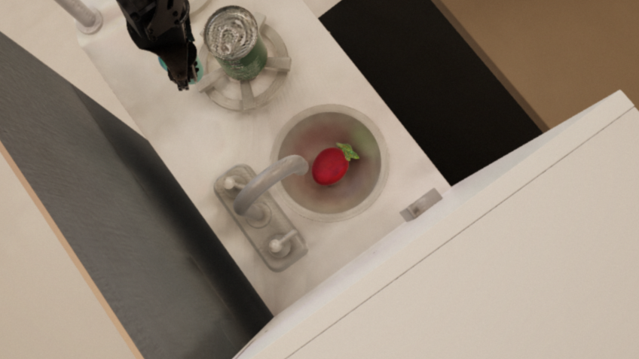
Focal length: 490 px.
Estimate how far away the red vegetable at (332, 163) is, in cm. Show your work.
Real size ~ 7.3 cm
Edge pixels: (314, 181), (350, 146)
Size in the image = sqrt((350 - 314)**2 + (181 - 146)**2) = 50 px
Distance from the camera = focal length * real size / size in the image = 490 * 7.3 / 50 = 71.5 cm
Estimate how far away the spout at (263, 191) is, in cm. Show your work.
Real size ~ 9.2 cm
Edge pixels: (241, 215), (298, 155)
Size in the image = sqrt((298 - 241)**2 + (215 - 155)**2) = 83 px
Distance from the camera = focal length * real size / size in the image = 490 * 9.2 / 83 = 54.3 cm
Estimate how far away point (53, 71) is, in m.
0.722
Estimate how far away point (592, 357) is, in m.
0.265
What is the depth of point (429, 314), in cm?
27.7
